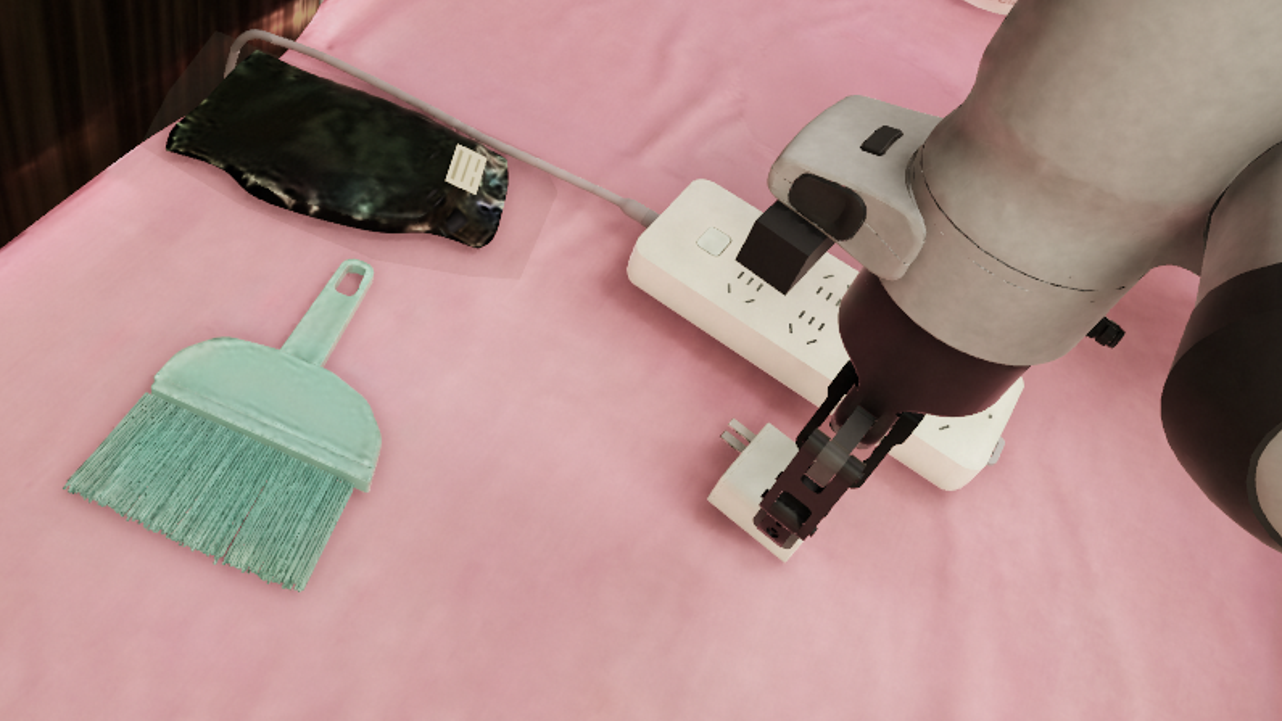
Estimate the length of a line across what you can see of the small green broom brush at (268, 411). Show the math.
Real span: about 12.4 cm
Endpoints: (178, 351), (371, 479)
Apparent span = sqrt((371 - 178)^2 + (479 - 351)^2) = 232 px
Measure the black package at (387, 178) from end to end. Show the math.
Real span: about 25.8 cm
Endpoints: (170, 90), (537, 239)
Apparent span = sqrt((537 - 170)^2 + (239 - 90)^2) = 396 px
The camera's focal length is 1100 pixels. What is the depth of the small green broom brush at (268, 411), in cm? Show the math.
Depth = focal length * real span / apparent span = 1100 * 12.4 / 232 = 58.8 cm
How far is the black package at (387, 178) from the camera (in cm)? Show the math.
Depth = focal length * real span / apparent span = 1100 * 25.8 / 396 = 71.7 cm
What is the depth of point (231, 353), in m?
0.58
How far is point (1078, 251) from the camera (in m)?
0.36
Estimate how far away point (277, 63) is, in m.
0.75
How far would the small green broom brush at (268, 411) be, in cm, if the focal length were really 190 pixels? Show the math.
Depth = focal length * real span / apparent span = 190 * 12.4 / 232 = 10.2 cm
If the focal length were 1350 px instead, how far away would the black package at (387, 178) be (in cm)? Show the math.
Depth = focal length * real span / apparent span = 1350 * 25.8 / 396 = 88.0 cm
